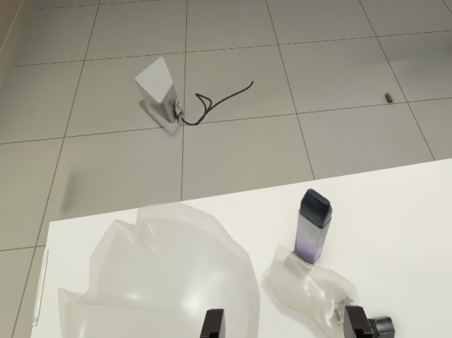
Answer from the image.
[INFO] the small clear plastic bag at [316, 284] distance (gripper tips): 11.6 centimetres
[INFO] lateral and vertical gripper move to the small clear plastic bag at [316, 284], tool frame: right: 3.1 centimetres / down: 5.4 centimetres
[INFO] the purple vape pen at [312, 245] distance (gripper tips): 11.9 centimetres
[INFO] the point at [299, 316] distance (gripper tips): 13.5 centimetres
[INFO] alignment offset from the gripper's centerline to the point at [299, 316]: right: 1.9 centimetres / down: 8.9 centimetres
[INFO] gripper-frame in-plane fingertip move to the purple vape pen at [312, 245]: right: 2.9 centimetres / down: 2.7 centimetres
